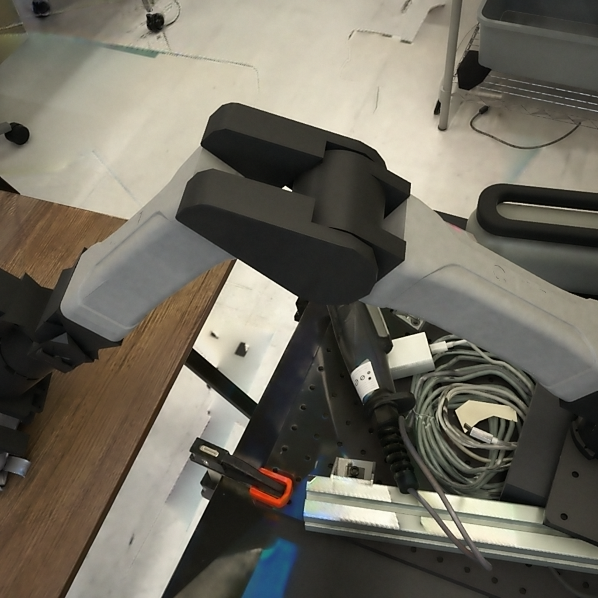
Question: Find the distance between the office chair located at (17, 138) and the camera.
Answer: 2.12 m

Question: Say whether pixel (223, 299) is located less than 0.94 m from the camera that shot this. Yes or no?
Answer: no

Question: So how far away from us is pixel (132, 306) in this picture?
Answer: 0.53 m

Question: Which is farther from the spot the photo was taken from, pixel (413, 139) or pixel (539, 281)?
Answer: pixel (413, 139)

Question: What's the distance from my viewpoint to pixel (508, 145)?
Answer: 1.99 m

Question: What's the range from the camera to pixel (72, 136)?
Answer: 2.16 m

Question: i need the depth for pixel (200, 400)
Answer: 1.59 m

